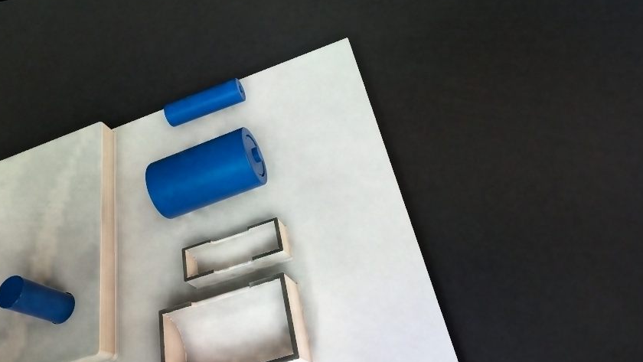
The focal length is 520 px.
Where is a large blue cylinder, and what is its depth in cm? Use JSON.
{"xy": [196, 176], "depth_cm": 27.1}
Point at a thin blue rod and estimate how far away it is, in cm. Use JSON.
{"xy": [202, 102], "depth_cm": 31.8}
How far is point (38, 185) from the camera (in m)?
0.331
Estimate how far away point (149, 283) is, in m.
0.286
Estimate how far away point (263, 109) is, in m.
0.317
